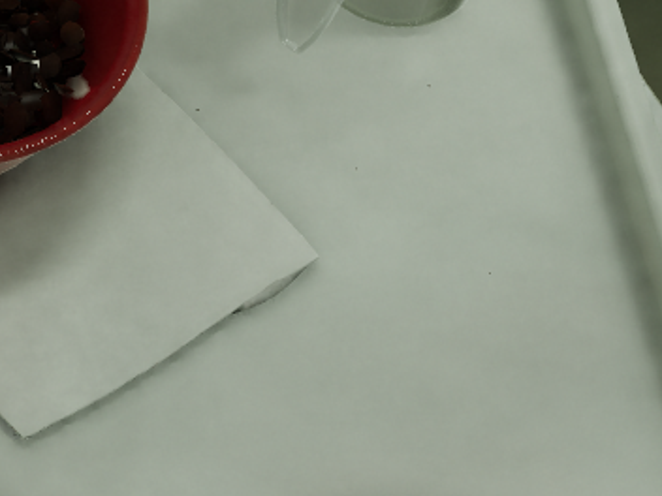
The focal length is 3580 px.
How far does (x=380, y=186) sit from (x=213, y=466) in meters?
0.148

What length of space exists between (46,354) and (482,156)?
7.96 inches

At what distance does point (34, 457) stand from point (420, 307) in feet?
0.539

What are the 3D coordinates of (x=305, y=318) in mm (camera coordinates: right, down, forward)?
(-9, 26, 1322)

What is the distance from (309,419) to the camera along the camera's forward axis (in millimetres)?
1296

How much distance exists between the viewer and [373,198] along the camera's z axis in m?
1.361

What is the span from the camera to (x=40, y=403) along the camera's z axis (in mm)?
1273

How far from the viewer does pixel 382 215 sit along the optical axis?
1358 millimetres

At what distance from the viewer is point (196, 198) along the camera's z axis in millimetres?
1340

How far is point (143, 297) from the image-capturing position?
51.51 inches

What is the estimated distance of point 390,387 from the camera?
1.311 meters

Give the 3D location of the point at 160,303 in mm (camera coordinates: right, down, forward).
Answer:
(-62, 20, 1308)

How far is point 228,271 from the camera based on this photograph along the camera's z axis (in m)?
1.323

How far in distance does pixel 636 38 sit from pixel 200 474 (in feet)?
3.918

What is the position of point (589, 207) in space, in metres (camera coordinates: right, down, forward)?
(0.099, -0.016, 1.379)

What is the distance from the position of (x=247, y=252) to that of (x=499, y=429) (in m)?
0.115

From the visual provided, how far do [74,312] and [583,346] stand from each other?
19.3cm

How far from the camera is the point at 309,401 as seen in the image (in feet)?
4.268
